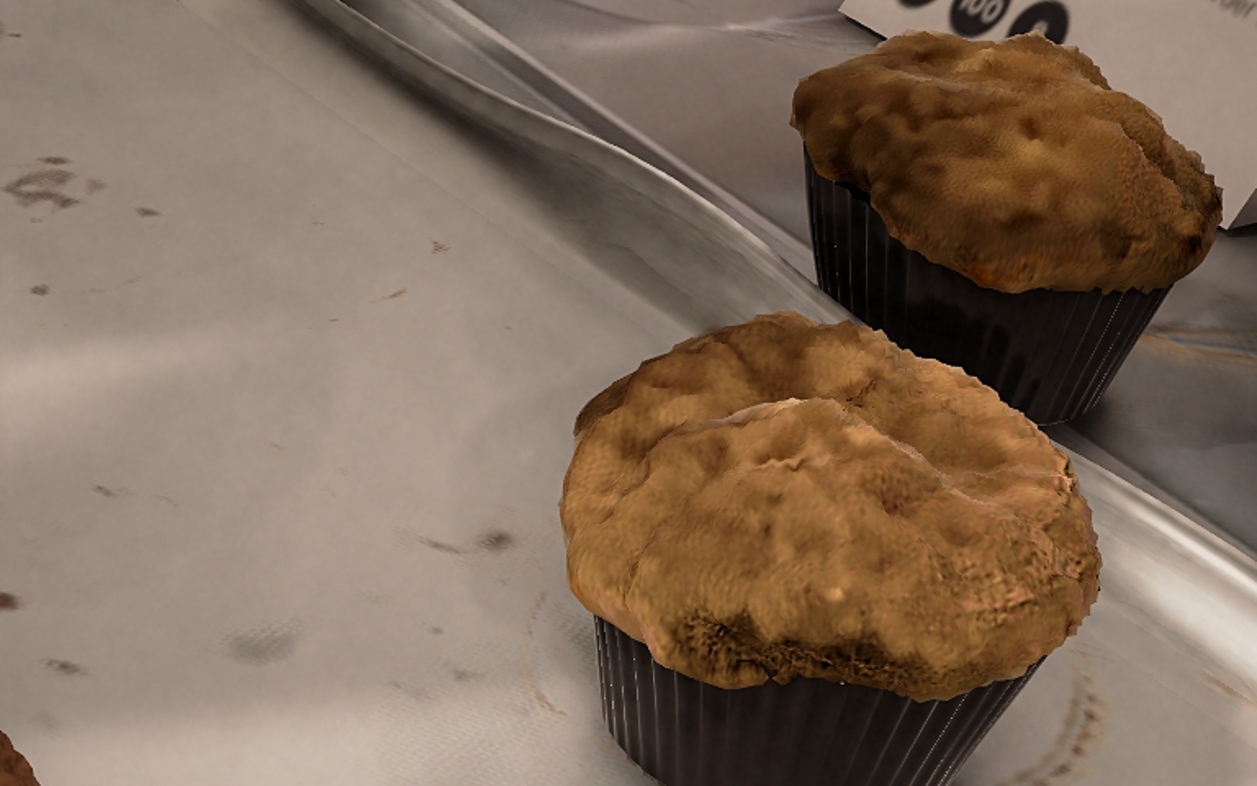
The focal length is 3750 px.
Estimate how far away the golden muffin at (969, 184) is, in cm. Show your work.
Physical size ~ 6.9 cm
Edges: (816, 70), (1150, 319)
Size in the image = sqrt((1150 - 816)**2 + (319 - 70)**2) = 417 px
Depth = focal length * physical size / size in the image = 3750 * 6.9 / 417 = 62.1 cm
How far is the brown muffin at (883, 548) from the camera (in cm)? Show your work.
Physical size ~ 7.1 cm
Edges: (566, 548), (1096, 548)
Size in the image = 1096 - 566 = 530 px
Depth = focal length * physical size / size in the image = 3750 * 7.1 / 530 = 50.2 cm
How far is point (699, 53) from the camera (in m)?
0.761
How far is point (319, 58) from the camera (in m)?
0.713
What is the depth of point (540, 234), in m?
0.661
